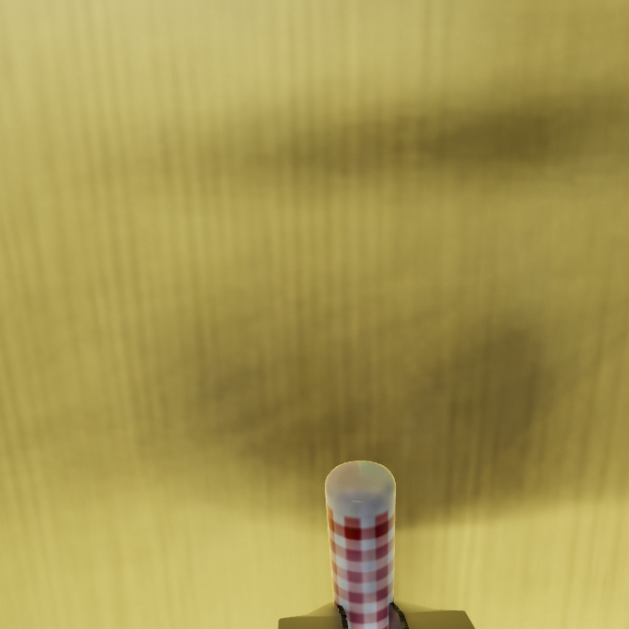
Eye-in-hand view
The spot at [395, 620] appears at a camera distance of 197 millimeters.
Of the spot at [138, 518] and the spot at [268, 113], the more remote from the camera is the spot at [138, 518].
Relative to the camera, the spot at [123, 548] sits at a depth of 271 millimeters.
